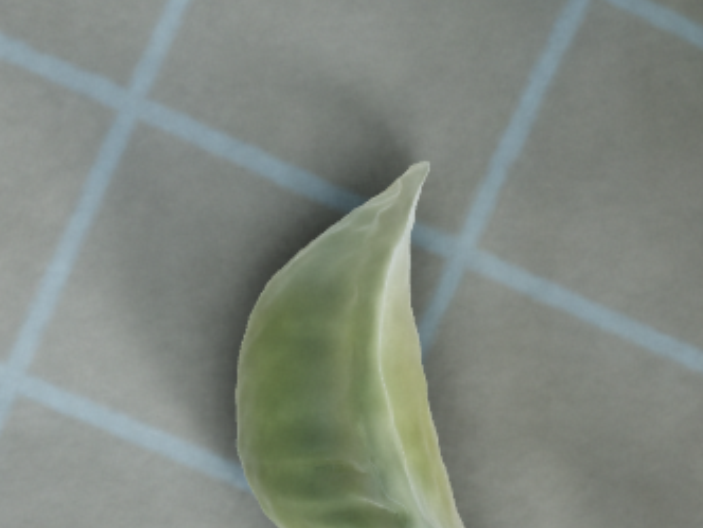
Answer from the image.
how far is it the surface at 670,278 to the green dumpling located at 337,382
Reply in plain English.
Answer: Straight-line distance, the surface at 670,278 to the green dumpling located at 337,382: 2 in.
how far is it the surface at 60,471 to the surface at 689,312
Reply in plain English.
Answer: Straight-line distance, the surface at 60,471 to the surface at 689,312: 3 in.
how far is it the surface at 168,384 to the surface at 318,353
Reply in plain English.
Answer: Straight-line distance, the surface at 168,384 to the surface at 318,353: 1 in.
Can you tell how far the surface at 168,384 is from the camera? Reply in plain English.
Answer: From the look of it, the surface at 168,384 is 6 in from the camera.
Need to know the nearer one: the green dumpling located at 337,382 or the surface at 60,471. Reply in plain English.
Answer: In this photo, of the green dumpling located at 337,382 and the surface at 60,471, the one closer to the camera is the green dumpling located at 337,382.
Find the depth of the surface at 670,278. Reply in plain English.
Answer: Along the camera's viewing axis, the surface at 670,278 is 7 in out.
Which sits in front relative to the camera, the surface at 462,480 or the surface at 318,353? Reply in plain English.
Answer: Looking at the surface at 462,480 and the surface at 318,353, the camera sits closer to the surface at 318,353.
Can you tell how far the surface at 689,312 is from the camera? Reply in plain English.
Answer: The range from the camera to the surface at 689,312 is 7 in.
